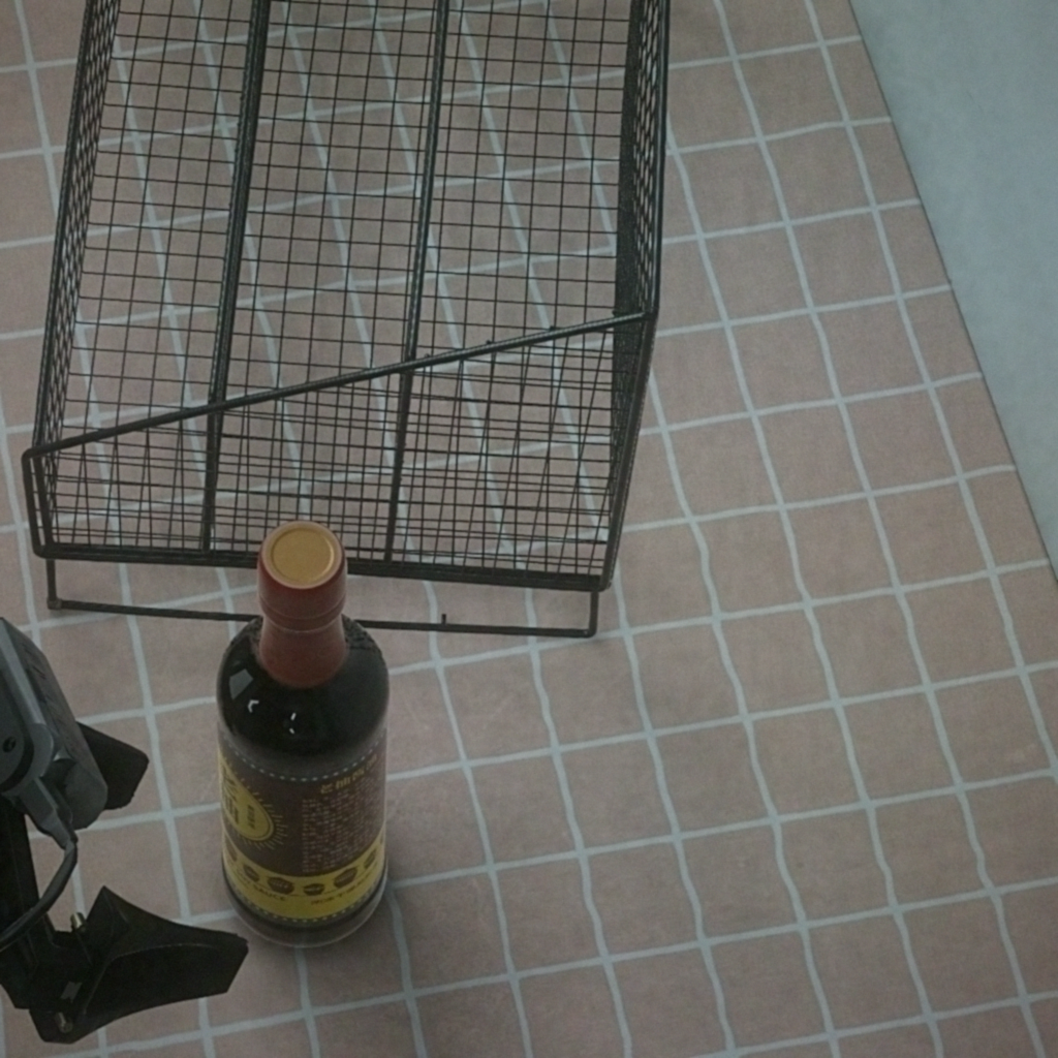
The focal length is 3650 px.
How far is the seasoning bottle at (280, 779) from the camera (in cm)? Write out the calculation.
Real size ≈ 6.0 cm
Edge pixels: (219, 779), (387, 781)
Size in pixels = sqrt((387 - 219)^2 + (781 - 779)^2) = 168 px
Depth = focal length * real size / size in pixels = 3650 * 6.0 / 168 = 130.4 cm
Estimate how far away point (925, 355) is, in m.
1.543
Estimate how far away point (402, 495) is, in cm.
149.5
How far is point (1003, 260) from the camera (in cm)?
148.6
